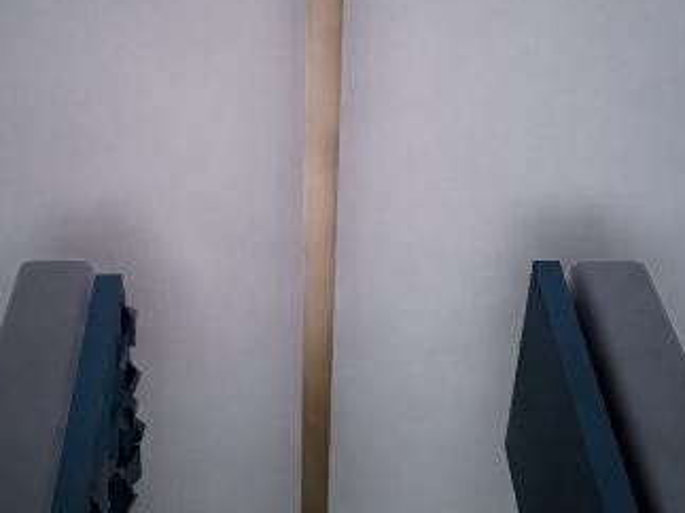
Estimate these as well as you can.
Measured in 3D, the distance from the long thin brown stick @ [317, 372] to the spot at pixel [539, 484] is 0.029 m.
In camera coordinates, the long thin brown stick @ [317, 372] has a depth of 0.116 m.
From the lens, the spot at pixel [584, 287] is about 0.093 m away.
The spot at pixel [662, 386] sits 0.085 m from the camera.
